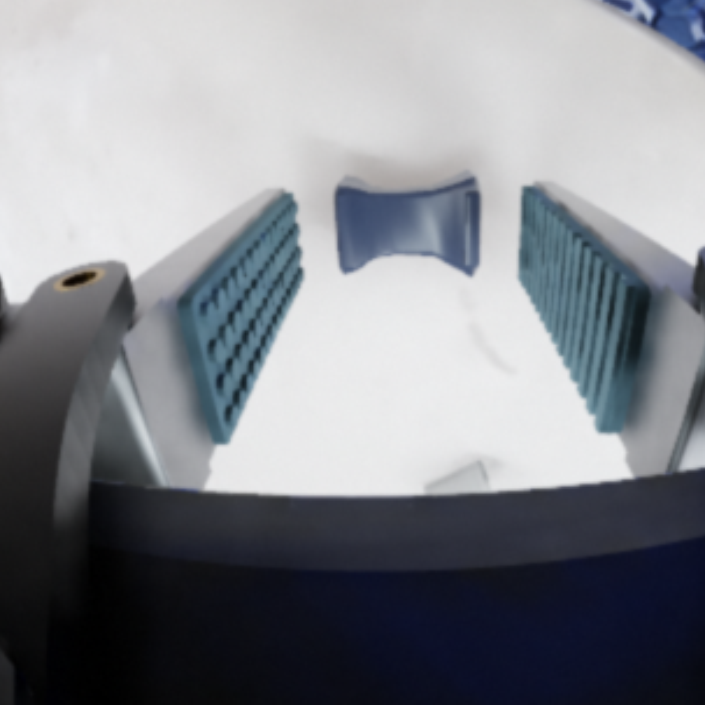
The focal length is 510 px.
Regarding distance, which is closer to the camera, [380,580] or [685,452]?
[380,580]

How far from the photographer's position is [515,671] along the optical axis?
17 mm

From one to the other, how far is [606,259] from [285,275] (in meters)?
0.060

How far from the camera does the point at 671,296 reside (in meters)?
0.046

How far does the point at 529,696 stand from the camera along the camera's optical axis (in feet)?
0.052

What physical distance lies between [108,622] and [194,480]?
4.2 cm

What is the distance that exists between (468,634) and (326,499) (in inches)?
0.43

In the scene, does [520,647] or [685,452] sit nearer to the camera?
[520,647]

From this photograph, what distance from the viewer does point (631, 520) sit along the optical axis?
23mm

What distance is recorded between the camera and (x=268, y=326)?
89 millimetres

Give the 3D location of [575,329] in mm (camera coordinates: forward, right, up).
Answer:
(72, 34, 3)

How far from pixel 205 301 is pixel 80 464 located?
0.123 ft

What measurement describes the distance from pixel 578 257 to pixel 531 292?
1.22 inches

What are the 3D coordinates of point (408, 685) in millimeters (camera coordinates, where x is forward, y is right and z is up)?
(17, 2, -13)

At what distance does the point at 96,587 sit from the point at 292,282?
9.0cm

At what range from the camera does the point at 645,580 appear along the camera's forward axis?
1.9 cm

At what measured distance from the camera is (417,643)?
0.019 m

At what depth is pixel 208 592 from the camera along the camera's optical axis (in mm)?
22

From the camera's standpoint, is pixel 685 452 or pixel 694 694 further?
pixel 685 452

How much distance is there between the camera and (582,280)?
0.221 feet

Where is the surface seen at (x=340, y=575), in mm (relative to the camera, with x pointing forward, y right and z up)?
(22, -1, -10)
